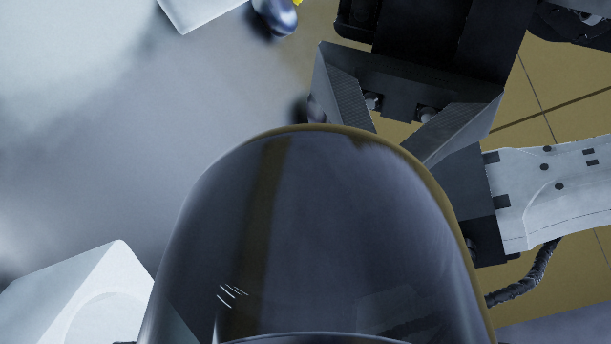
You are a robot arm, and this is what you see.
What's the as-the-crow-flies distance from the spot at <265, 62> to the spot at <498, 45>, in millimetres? 378
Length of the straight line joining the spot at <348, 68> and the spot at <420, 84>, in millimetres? 25
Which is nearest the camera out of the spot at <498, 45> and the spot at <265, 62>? spot at <498, 45>
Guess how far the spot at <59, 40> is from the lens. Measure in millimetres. 354
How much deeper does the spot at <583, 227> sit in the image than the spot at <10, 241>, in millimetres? 177
